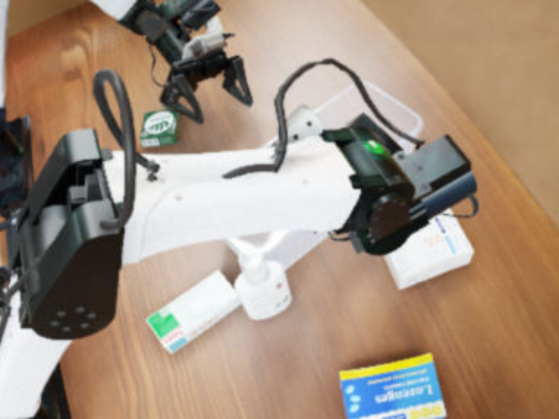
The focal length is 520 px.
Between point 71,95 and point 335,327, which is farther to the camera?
point 71,95

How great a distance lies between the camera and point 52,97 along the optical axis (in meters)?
0.994

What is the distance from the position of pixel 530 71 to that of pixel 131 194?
555mm

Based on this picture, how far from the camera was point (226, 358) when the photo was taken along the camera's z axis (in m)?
0.648

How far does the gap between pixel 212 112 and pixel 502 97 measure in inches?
19.27

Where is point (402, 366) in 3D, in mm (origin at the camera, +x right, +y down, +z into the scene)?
(144, 186, 578)

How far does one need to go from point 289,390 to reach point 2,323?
363 mm

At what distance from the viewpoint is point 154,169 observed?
1.038 feet

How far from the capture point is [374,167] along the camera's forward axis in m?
0.396

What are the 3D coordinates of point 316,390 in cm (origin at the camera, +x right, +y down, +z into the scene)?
(4.5, 22.3, 61.0)

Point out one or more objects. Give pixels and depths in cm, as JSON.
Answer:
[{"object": "small dark green box", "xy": [165, 126], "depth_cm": 85.4}, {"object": "white small bottle", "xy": [266, 293], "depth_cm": 61.1}, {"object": "white box", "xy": [219, 303], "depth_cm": 66.4}]

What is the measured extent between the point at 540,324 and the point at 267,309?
35.9 cm

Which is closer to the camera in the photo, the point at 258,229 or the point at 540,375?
the point at 258,229

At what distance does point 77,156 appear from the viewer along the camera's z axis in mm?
310

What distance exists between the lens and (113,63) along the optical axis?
3.353 feet

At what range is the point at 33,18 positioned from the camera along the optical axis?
3.811ft

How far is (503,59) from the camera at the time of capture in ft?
2.090
